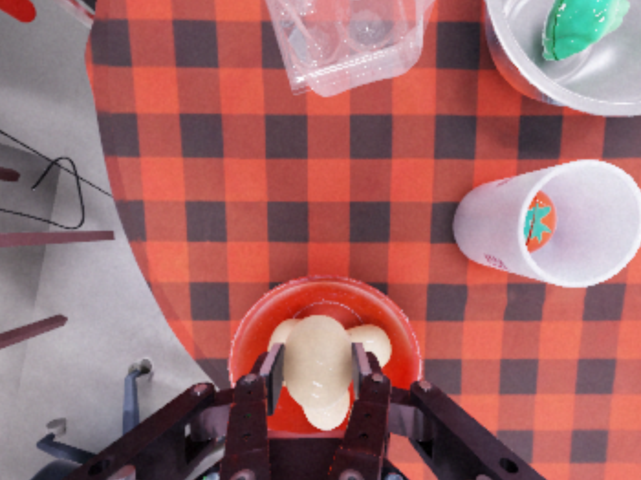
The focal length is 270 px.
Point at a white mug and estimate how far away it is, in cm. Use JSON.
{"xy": [596, 235], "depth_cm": 20.2}
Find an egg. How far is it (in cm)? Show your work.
Location: (328, 341)
Edges: (318, 315), (318, 410)
Size in the image = 410 - 315 = 95 px
Actual size ≈ 5.3 cm
Depth = focal length × actual size / size in the image = 270 × 5.3 / 95 = 15.1 cm
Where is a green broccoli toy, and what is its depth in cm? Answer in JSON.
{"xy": [577, 13], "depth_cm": 21.0}
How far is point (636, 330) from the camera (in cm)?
28.2
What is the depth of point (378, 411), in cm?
9.4
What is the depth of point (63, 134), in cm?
96.6
